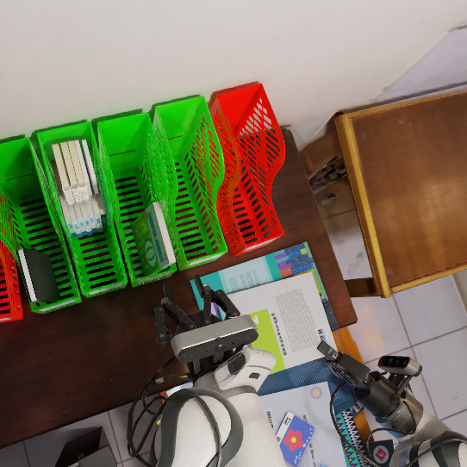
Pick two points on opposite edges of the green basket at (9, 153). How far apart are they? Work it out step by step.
True size ≈ 30.2 cm
Opposite edges: (3, 143), (51, 311)
Size in the image = sqrt((51 - 3)^2 + (311 - 143)^2) = 175 px
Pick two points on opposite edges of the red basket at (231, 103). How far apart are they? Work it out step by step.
True size ≈ 29.7 cm
Opposite edges: (244, 87), (255, 248)
Size in the image = sqrt((255 - 244)^2 + (248 - 87)^2) = 161 px
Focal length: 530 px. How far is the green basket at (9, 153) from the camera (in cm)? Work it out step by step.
Depth = focal length * true size / size in the image = 530 * 30.2 / 175 = 91.5 cm
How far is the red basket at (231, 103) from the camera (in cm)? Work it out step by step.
Depth = focal length * true size / size in the image = 530 * 29.7 / 161 = 97.8 cm
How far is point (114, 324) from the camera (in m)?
1.045
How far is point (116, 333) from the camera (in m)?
1.043
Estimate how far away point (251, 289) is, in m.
1.083
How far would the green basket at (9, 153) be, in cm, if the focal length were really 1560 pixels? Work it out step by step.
Depth = focal length * true size / size in the image = 1560 * 30.2 / 175 = 269.2 cm
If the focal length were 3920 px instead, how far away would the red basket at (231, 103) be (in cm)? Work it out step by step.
Depth = focal length * true size / size in the image = 3920 * 29.7 / 161 = 723.1 cm
